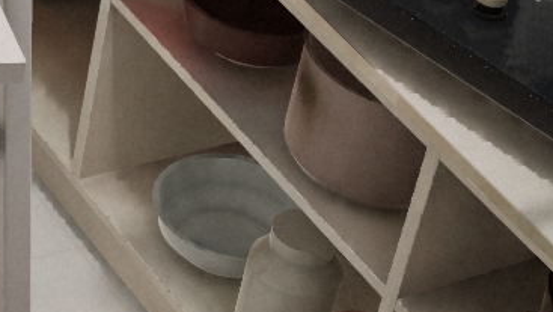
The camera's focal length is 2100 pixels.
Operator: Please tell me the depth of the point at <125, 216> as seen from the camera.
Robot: From the lens, the point at <125, 216> is about 3.15 m away.
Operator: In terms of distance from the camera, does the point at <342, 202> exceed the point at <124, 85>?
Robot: no
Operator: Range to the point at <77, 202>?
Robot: Seen from the camera, the point at <77, 202> lies at a depth of 3.28 m.
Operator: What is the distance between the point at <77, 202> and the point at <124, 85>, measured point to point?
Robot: The vector from the point at <77, 202> to the point at <124, 85> has a length of 0.25 m.
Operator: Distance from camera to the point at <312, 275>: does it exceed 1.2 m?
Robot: yes
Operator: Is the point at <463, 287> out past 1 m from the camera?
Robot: yes
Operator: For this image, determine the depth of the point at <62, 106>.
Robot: The point at <62, 106> has a depth from the camera of 3.34 m.
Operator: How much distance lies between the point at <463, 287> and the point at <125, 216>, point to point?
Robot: The point at <125, 216> lies at a distance from the point at <463, 287> of about 0.71 m.
